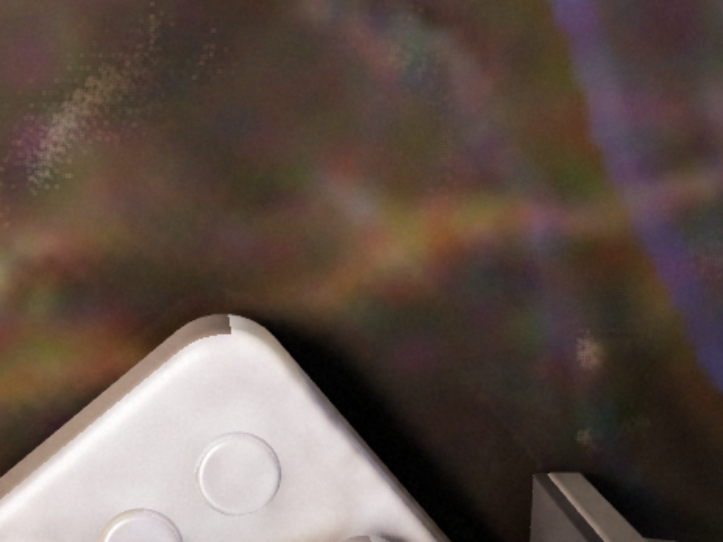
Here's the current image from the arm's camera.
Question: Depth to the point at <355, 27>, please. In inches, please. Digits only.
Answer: 4.6

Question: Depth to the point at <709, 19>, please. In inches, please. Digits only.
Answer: 4.9

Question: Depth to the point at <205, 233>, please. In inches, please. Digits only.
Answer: 4.7

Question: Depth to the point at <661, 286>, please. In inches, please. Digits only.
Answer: 5.0

